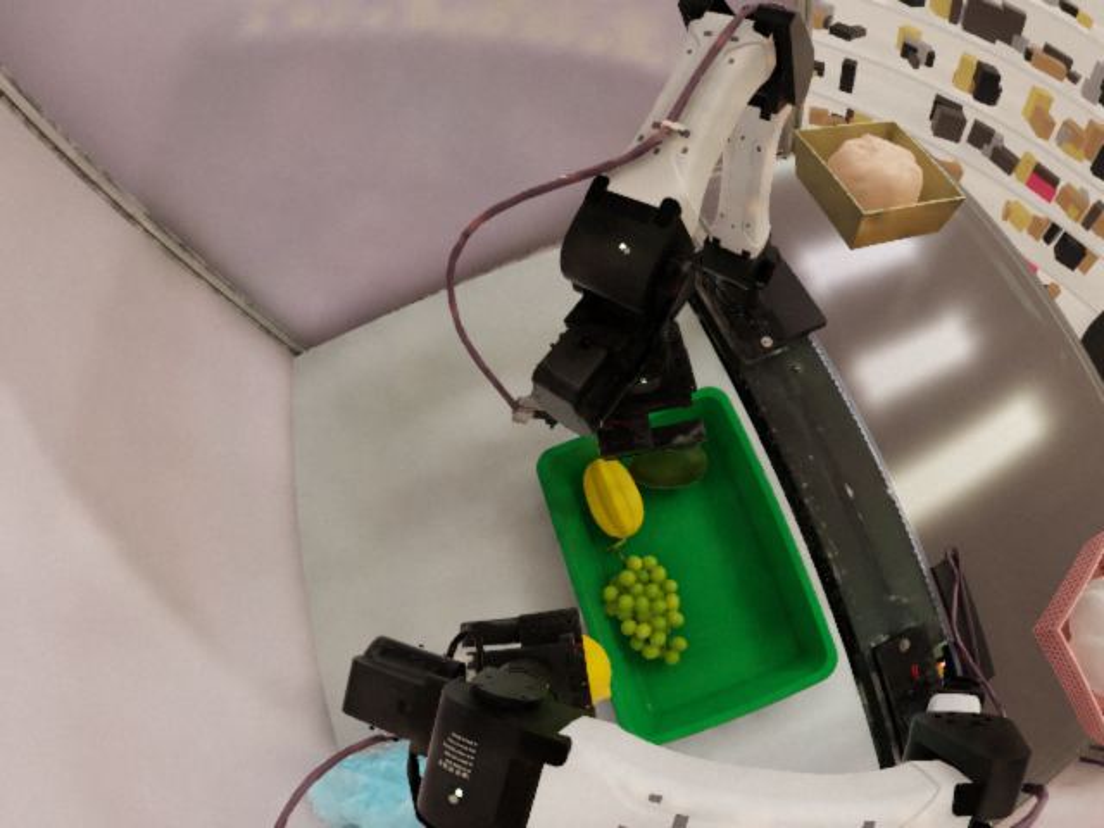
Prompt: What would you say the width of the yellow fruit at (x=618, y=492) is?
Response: 2.5 inches

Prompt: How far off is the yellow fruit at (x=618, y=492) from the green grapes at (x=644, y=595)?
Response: 5.0 inches

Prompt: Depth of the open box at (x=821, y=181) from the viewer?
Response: 25.8 inches

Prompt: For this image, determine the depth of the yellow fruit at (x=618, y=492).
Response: 22.4 inches

